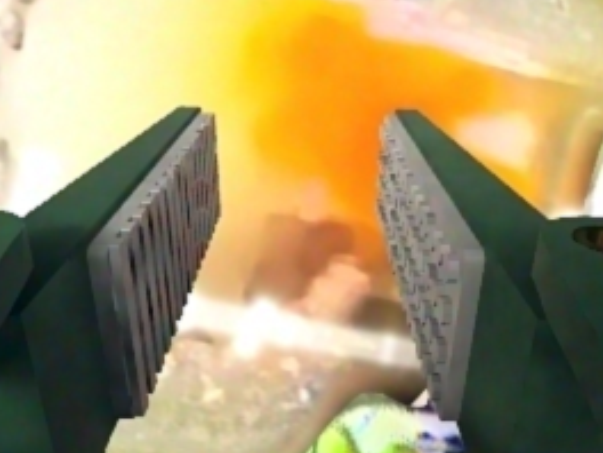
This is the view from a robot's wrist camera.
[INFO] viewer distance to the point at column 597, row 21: 249 mm.
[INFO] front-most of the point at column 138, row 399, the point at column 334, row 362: The point at column 138, row 399.
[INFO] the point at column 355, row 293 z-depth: 227 mm.
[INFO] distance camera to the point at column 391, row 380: 225 mm.
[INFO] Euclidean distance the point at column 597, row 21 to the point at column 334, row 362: 180 mm.
